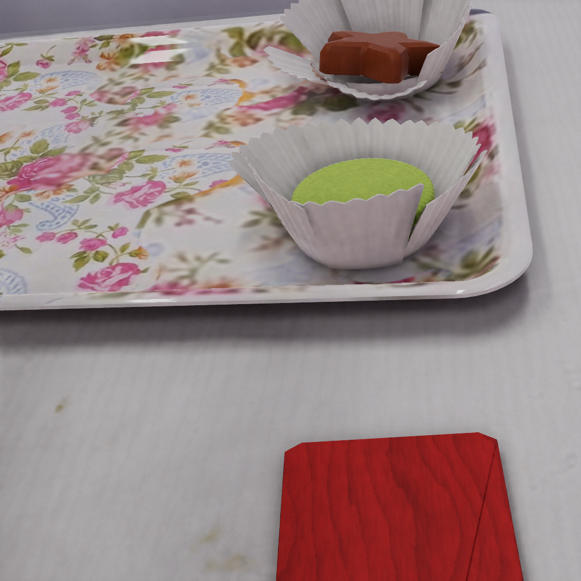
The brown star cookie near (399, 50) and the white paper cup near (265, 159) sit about 8.9 centimetres from each other.
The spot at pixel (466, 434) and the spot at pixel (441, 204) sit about 6.9 centimetres from each other.
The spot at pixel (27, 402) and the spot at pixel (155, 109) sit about 17.5 centimetres from each other.
